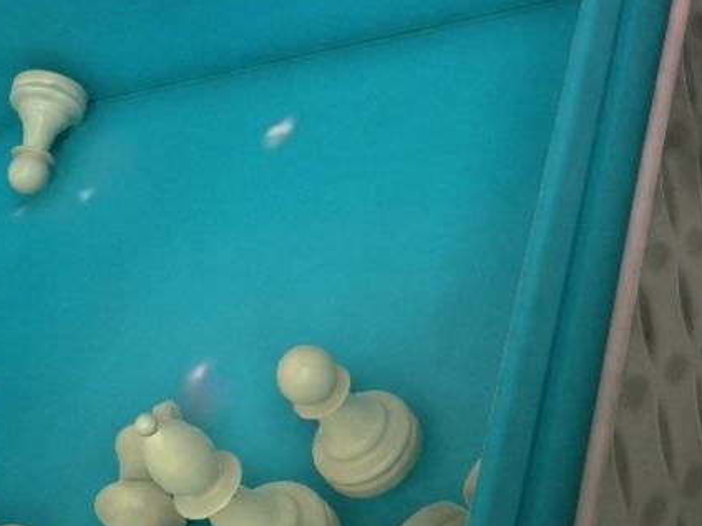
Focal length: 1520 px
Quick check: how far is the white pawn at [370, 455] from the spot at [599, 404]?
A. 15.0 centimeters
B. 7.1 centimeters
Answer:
B. 7.1 centimeters
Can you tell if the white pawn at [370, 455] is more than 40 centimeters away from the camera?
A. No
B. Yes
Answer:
A. No
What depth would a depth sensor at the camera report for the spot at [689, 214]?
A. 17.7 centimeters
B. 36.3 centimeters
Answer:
A. 17.7 centimeters
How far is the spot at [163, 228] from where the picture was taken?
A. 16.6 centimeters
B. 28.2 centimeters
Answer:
B. 28.2 centimeters
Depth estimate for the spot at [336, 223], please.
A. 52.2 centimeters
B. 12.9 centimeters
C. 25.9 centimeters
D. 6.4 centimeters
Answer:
C. 25.9 centimeters
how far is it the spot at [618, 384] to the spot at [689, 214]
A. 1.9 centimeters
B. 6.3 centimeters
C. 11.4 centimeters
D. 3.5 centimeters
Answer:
D. 3.5 centimeters
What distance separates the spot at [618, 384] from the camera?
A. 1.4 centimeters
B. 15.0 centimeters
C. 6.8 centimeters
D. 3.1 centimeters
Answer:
B. 15.0 centimeters
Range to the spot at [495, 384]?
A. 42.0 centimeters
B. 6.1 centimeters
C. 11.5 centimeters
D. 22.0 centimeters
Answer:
D. 22.0 centimeters
